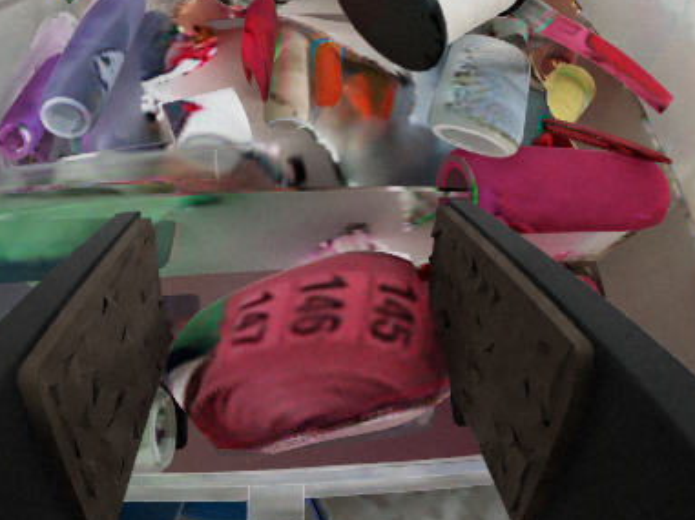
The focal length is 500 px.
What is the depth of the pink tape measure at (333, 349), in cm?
7.7
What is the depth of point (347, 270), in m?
0.07
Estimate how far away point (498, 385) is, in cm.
5.6
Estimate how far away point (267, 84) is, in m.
0.10
